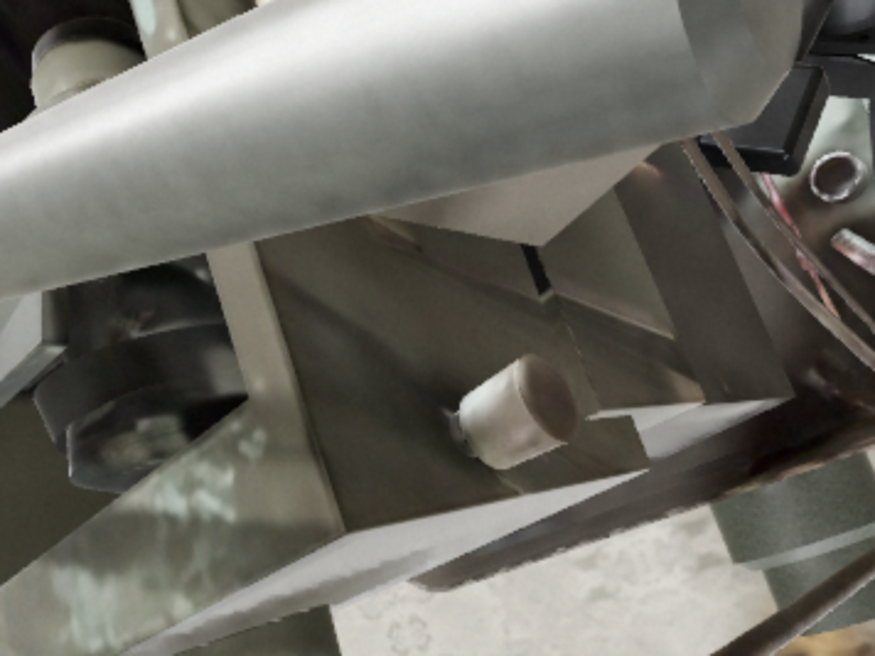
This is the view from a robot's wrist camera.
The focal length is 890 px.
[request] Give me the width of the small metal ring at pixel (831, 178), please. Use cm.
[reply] 3.0
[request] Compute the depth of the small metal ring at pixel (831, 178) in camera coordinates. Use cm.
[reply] 52.3
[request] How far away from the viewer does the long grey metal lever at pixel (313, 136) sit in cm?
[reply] 5.5
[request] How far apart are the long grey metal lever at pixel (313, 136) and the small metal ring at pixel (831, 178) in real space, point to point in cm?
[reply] 55.2
